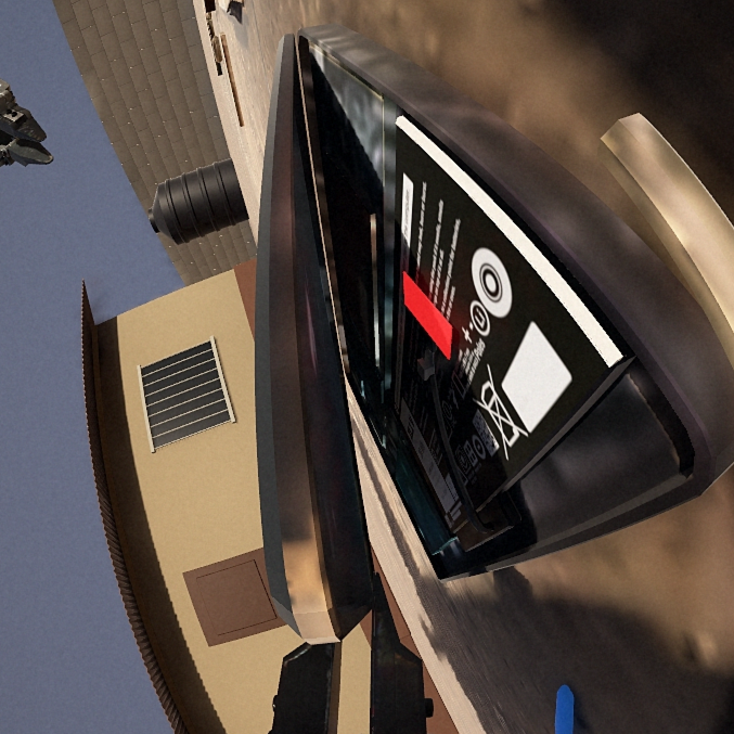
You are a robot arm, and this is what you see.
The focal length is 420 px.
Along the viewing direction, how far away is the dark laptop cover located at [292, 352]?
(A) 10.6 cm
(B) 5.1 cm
B

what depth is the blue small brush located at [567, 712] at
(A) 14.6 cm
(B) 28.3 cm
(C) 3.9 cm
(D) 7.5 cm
A

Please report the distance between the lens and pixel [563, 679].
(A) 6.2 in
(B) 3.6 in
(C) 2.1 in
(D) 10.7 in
A

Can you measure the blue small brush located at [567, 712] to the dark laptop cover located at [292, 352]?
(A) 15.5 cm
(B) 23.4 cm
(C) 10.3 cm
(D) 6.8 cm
B

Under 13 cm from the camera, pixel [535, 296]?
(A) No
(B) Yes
B

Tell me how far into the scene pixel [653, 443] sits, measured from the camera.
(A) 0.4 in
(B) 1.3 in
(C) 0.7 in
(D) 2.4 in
D

